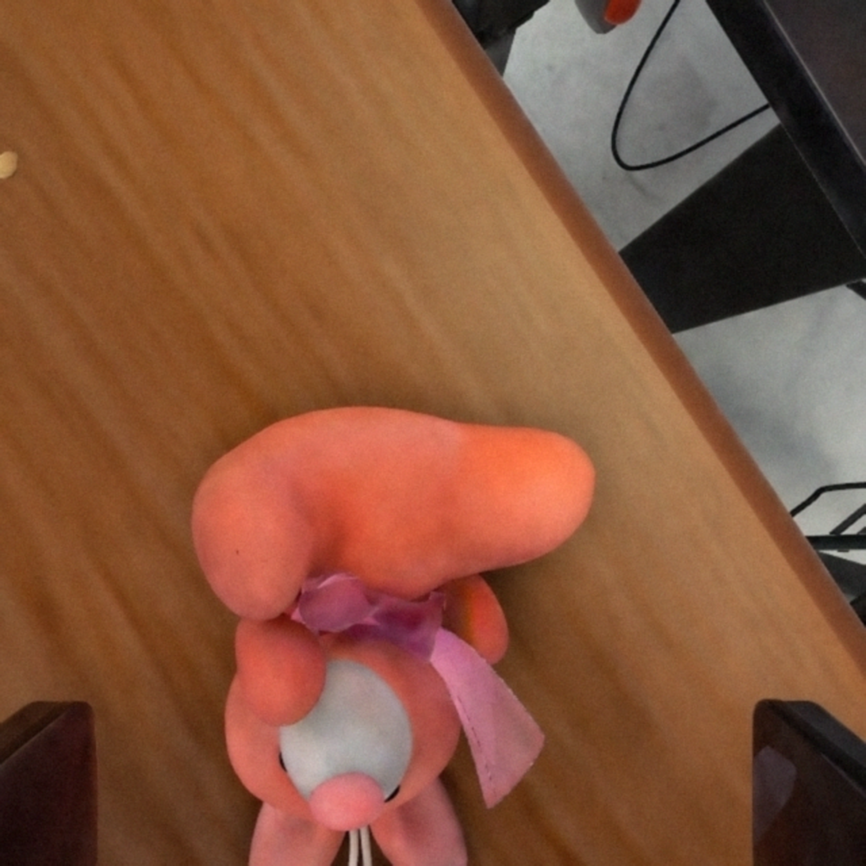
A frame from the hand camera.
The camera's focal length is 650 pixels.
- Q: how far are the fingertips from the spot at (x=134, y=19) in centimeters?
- 12.1 cm.
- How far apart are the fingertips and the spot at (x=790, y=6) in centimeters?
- 18.1 cm.
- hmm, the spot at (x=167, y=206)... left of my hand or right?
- Left.
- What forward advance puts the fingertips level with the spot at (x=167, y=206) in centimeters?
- 3.2 cm.
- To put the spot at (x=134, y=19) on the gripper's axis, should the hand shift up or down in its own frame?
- Up.
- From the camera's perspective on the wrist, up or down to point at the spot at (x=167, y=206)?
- Up.
